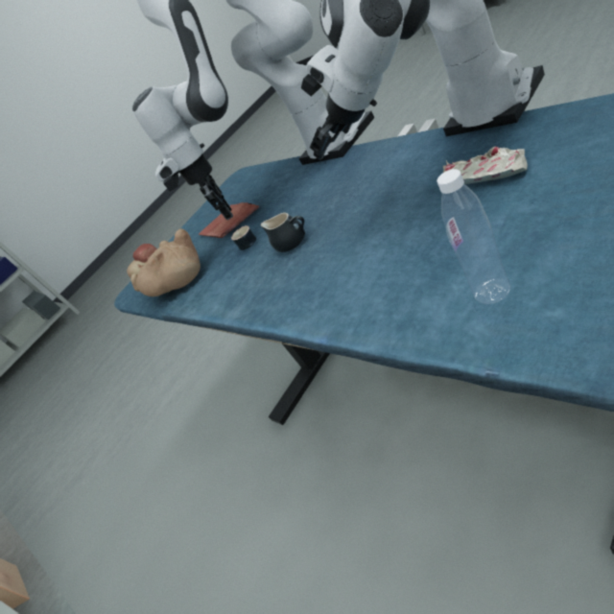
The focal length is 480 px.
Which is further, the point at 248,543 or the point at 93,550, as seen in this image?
the point at 93,550

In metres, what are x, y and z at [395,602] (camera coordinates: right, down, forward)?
(0.223, 0.741, 1.214)

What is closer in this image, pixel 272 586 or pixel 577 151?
pixel 577 151

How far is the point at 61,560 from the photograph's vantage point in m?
1.942

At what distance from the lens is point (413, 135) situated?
1.271 meters

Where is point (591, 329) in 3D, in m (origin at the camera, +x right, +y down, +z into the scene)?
(0.363, 0.029, 0.616)

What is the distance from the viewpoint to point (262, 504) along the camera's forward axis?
1634 mm

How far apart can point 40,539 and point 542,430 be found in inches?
81.82

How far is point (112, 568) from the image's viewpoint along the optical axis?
1775 mm

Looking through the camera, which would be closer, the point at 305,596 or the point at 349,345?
the point at 349,345

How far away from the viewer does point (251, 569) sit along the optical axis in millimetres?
1483

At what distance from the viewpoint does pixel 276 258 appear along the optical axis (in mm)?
1180

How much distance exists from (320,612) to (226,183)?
1.402 m

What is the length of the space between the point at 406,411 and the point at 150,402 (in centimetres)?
139.2

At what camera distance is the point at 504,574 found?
1.137 meters

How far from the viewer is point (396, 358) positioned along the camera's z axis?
2.472ft

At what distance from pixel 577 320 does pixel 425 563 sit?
0.883 m

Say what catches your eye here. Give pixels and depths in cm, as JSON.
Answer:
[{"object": "clear plastic water bottle", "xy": [485, 272], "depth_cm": 69.0}, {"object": "tan plush toy", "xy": [146, 265], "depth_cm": 127.3}, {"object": "folded salmon-red cloth", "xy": [224, 228], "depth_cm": 145.9}, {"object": "snack packet", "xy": [483, 171], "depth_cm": 93.9}, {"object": "black pitcher", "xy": [282, 240], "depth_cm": 114.2}]
